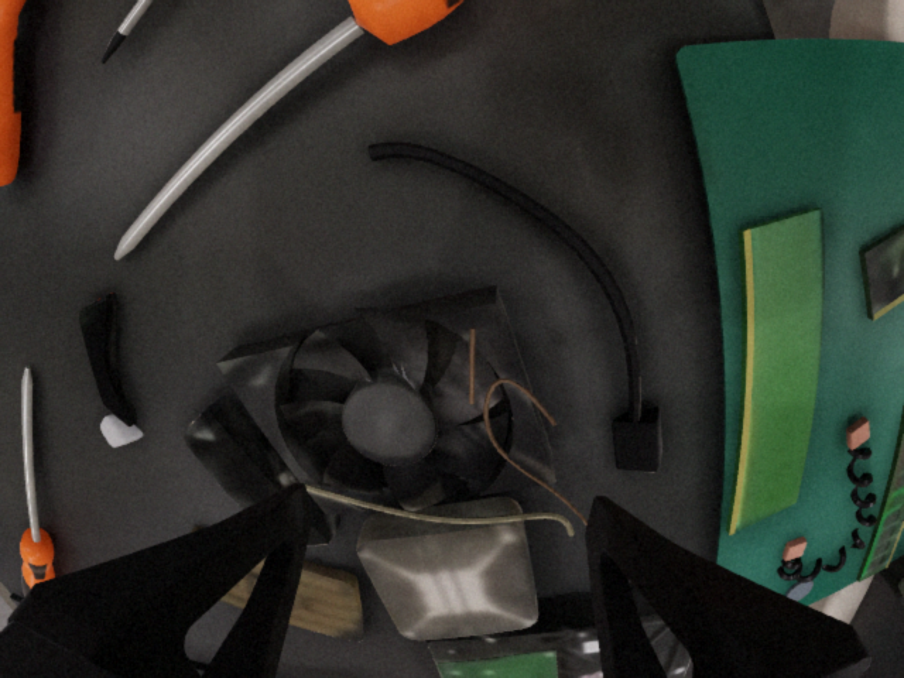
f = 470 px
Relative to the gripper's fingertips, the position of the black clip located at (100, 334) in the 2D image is higher.
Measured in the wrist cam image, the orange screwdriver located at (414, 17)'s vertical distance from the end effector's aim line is 127 mm up.
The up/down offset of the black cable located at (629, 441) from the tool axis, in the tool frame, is 14 mm down.
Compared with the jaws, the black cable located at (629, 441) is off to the right.
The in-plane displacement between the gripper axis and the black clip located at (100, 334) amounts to 152 mm left and 26 mm up.
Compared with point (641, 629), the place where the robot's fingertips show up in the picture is higher.
